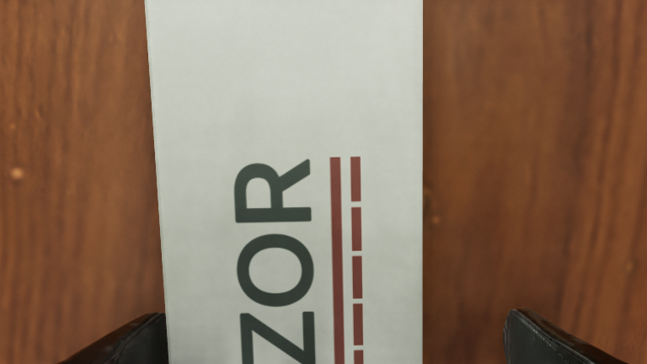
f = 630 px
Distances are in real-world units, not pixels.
Point (537,113) lies at a distance from point (26,50) of about 13.2 cm.
Seen from the camera, point (278,147) lies at a depth of 12.9 cm.
The range from the camera to point (274,307) is 13.5 cm.
Point (274,307) lies at a distance from point (3,234) of about 8.3 cm.
Looking through the camera, point (101,190) is about 16.6 cm away.
Measured point to point, point (168,50) and point (278,147) are 2.9 cm apart.
In this image, the depth of point (26,50) is roughly 16.1 cm.
